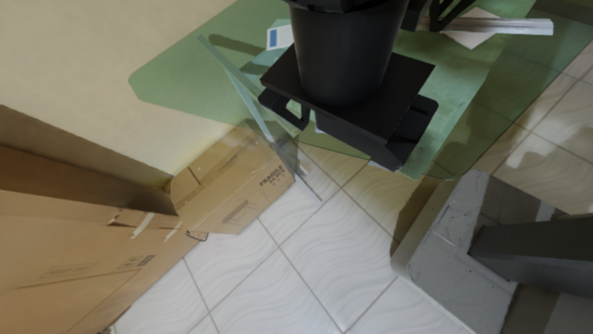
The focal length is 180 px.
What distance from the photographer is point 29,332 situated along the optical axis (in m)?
0.61

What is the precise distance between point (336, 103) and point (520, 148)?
1.37 metres

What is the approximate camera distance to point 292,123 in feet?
0.67

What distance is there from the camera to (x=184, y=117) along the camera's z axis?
63.9 cm

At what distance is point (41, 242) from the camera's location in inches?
17.44

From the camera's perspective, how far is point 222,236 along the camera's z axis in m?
1.01

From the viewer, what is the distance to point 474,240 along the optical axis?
0.62 meters

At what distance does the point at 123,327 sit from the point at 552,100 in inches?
99.80

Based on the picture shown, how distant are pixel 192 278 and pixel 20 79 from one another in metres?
0.96

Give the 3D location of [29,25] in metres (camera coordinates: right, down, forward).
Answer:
(-0.484, -0.257, 0.332)

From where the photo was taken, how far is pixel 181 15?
0.46 m

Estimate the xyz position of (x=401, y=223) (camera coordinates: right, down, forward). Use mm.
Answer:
(512, 272, 890)

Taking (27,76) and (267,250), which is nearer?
(27,76)

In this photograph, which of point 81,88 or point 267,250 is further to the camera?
point 267,250

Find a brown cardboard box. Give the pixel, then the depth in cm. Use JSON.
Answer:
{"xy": [259, 177], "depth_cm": 73.5}

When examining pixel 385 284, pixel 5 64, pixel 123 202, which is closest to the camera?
pixel 5 64

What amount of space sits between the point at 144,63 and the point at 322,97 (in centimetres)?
58.4

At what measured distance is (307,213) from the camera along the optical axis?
0.98 m

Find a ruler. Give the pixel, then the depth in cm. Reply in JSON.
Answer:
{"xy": [465, 22], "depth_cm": 27.6}
